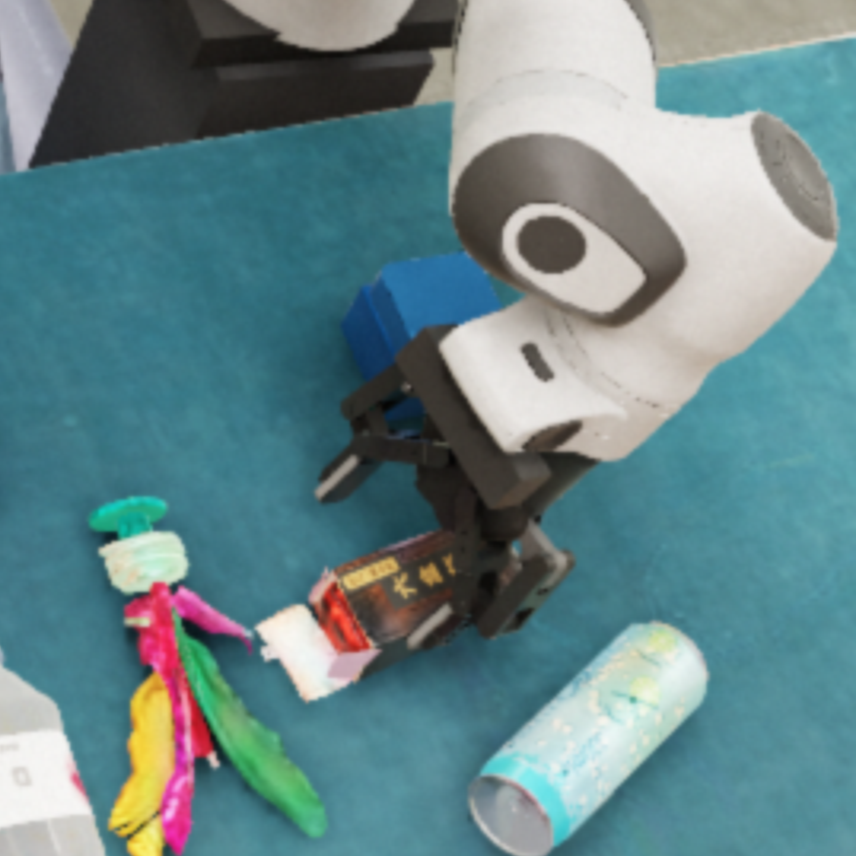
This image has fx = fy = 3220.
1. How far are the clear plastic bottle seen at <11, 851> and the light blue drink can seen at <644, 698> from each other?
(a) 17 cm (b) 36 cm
b
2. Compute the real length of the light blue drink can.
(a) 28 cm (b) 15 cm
b
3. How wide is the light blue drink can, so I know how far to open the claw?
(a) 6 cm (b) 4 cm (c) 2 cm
a
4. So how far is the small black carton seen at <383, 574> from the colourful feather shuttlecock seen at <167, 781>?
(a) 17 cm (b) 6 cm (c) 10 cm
a
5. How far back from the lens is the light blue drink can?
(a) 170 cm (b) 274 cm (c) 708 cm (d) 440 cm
a
